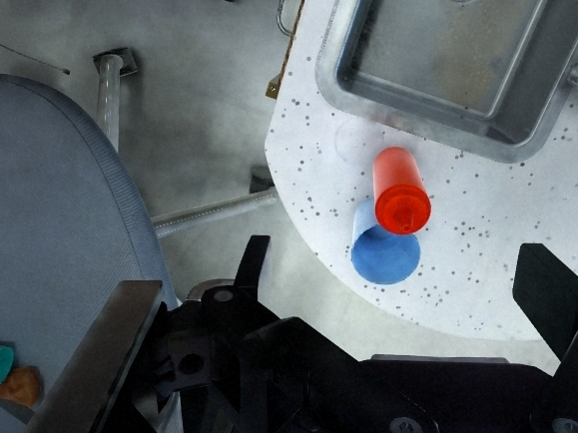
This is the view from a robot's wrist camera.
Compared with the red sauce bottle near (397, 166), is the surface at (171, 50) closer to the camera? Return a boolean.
false

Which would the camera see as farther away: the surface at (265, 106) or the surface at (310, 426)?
the surface at (265, 106)

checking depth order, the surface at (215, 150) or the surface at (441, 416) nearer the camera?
the surface at (441, 416)

